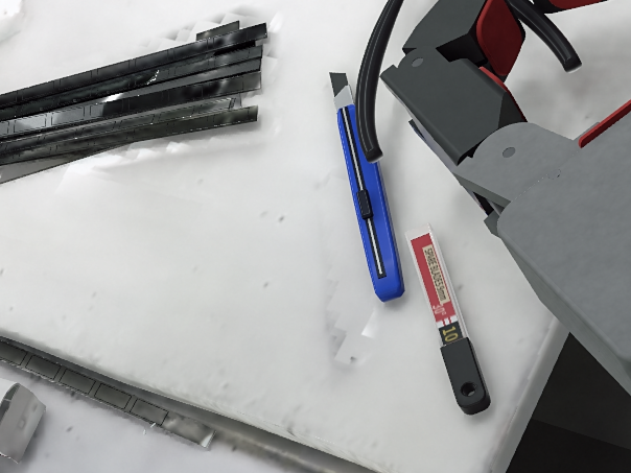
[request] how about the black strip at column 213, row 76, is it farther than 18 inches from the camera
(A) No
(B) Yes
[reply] B
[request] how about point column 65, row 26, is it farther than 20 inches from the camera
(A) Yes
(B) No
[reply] A
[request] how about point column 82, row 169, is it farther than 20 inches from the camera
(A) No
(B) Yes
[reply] B
